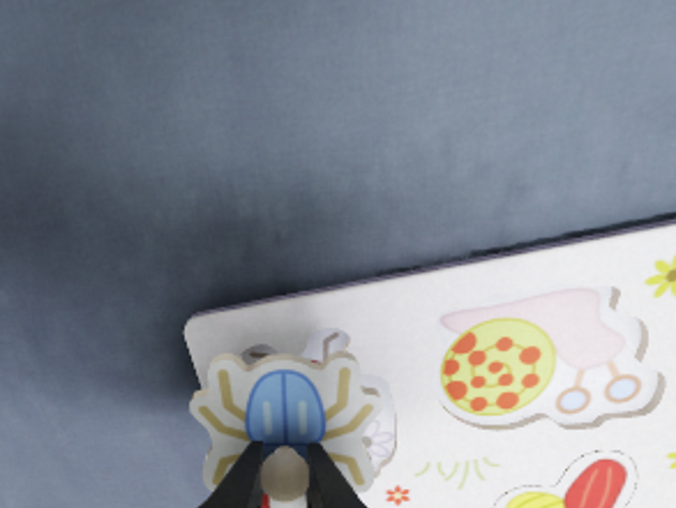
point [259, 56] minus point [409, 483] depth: -2cm
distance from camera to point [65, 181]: 12cm
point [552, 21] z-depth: 13cm
